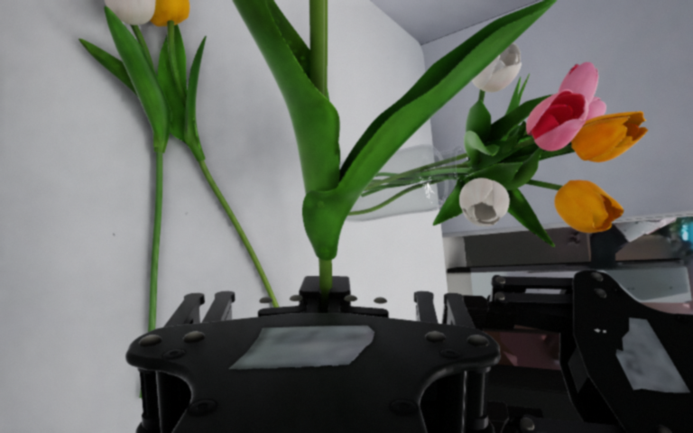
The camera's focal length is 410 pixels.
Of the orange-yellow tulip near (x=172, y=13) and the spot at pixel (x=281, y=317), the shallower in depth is the spot at pixel (x=281, y=317).
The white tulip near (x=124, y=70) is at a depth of 30.2 centimetres.
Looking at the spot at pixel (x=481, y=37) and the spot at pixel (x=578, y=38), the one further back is the spot at pixel (x=578, y=38).
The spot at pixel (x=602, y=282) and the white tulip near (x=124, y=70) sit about 33.4 centimetres from each other.
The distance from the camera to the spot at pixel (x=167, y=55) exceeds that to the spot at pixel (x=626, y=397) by 19.7 centimetres.
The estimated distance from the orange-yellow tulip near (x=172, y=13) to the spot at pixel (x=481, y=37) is 30.1 centimetres.
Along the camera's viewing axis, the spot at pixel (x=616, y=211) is 30.4 centimetres out.
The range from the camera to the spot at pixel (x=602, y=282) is 19.0 centimetres.
